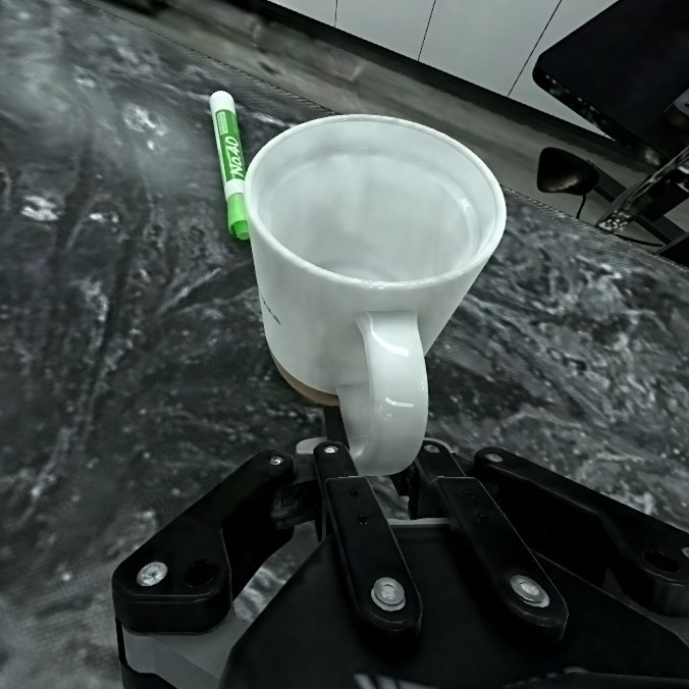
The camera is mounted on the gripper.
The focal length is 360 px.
From the lens, the white mug is about 114 mm away.
Along its longest axis, the white mug measures 124 mm.
Side to side, the width of the white mug is about 72 mm.
Along the camera's viewing axis, the green pen at (231, 171) is 246 mm out.
The distance from the white mug at (338, 313) to the green pen at (231, 171) is 180 mm.
